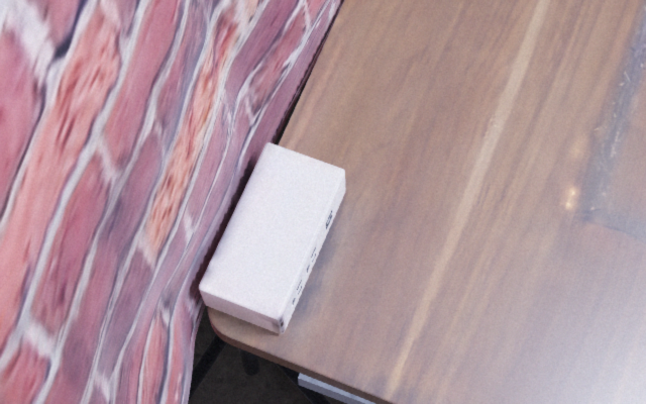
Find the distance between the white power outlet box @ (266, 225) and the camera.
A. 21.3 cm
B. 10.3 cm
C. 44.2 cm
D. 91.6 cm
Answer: D
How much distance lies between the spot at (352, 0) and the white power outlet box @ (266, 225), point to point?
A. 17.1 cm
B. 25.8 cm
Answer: B
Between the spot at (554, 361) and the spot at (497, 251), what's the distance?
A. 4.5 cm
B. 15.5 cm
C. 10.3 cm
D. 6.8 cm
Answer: C
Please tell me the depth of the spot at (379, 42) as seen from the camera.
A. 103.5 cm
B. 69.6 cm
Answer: A
